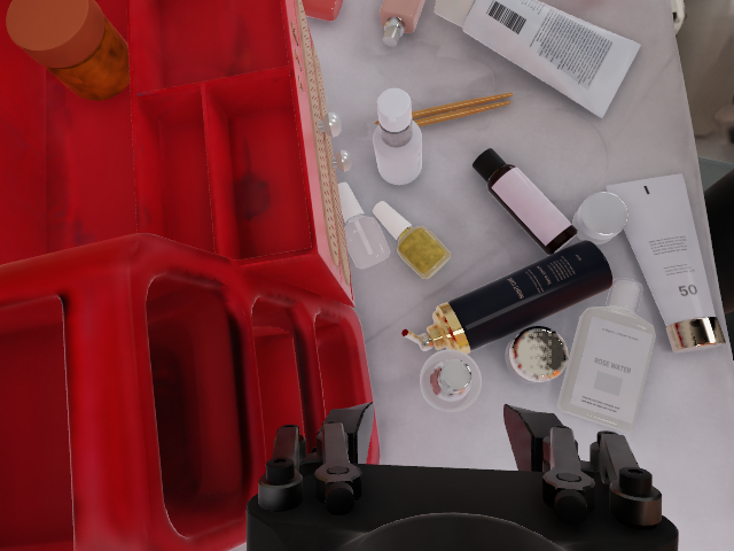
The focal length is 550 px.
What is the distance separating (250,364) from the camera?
0.883 ft

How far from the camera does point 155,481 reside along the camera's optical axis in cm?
19.0

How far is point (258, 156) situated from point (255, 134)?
15mm

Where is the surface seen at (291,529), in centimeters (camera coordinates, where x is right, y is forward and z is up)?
(-1.6, 11.3, -5.2)

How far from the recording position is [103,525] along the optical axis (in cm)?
18.4

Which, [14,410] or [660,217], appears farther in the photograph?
[660,217]

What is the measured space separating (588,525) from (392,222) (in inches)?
13.66

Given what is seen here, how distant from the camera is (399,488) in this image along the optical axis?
0.431 feet

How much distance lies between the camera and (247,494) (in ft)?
0.835

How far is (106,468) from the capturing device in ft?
0.618

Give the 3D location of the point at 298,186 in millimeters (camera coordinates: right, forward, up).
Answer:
(-40, 323, 53)

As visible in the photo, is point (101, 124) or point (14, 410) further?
point (101, 124)

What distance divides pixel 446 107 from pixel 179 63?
9.09 inches

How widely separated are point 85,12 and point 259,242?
0.512ft

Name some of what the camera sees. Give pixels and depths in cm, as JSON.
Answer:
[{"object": "large white tube", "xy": [590, 72], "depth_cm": 46.7}, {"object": "pink-labeled brown bottle", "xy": [535, 212], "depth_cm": 42.8}, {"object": "navy bottle", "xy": [540, 282], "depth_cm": 40.2}, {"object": "translucent bottle", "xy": [611, 371], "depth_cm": 39.9}]

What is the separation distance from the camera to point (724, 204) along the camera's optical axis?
0.491 metres

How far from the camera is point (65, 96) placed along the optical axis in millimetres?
353

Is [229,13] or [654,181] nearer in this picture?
[229,13]
